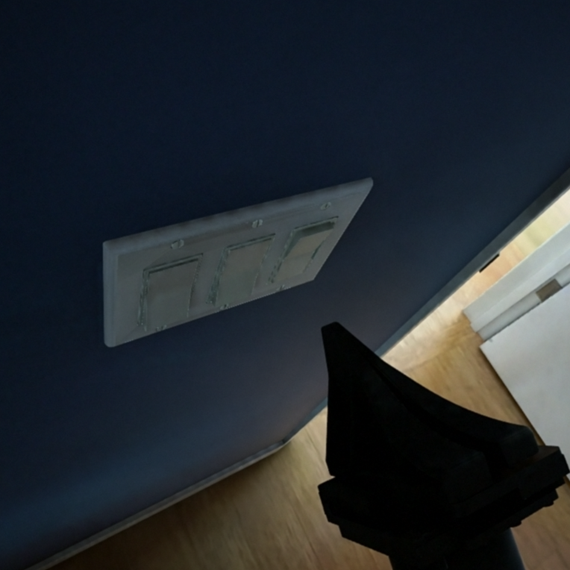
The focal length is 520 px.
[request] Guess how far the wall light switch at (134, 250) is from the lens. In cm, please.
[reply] 24.5 cm
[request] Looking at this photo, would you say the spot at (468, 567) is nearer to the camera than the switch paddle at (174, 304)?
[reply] yep
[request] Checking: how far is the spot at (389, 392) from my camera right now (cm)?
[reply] 24.8 cm
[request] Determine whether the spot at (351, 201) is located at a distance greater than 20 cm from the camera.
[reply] yep
